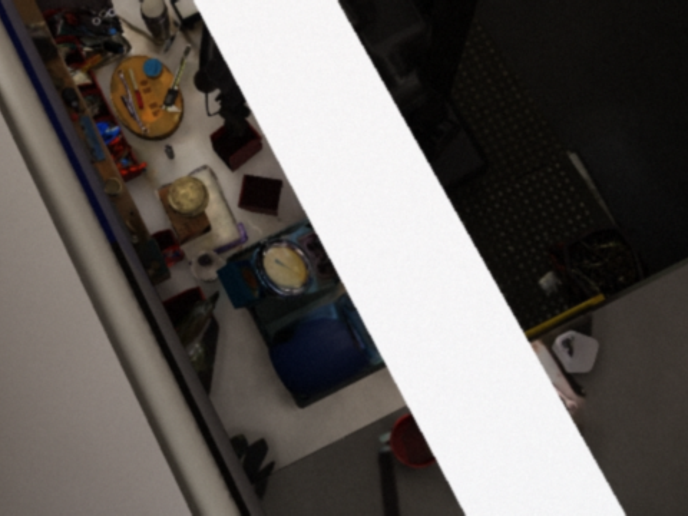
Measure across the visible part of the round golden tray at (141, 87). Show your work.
Real size: about 29.6 cm
Opposite edges: (127, 58), (166, 137)
Size in the image = sqrt((166 - 127)^2 + (137 - 58)^2) = 88 px
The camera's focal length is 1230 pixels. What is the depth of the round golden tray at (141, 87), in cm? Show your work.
Depth = focal length * real size / size in the image = 1230 * 29.6 / 88 = 413.7 cm
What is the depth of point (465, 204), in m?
4.771
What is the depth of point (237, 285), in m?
3.506
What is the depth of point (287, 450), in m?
3.747
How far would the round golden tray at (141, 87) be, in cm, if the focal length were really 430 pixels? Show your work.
Depth = focal length * real size / size in the image = 430 * 29.6 / 88 = 144.6 cm
